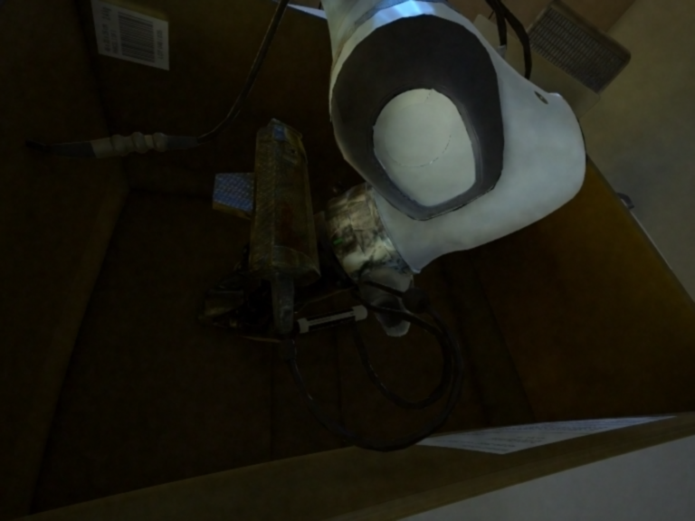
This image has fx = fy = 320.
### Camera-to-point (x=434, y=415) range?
About 398 mm from the camera.

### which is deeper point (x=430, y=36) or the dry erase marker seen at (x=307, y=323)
The dry erase marker seen at (x=307, y=323), it's more distant.

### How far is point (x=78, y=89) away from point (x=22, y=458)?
Just about 277 mm.

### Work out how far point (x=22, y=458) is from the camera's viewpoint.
231 mm from the camera.

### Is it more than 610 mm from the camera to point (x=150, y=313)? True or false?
false

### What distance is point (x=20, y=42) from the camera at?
187 mm or so.

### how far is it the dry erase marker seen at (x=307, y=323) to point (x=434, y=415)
My estimate is 194 mm.

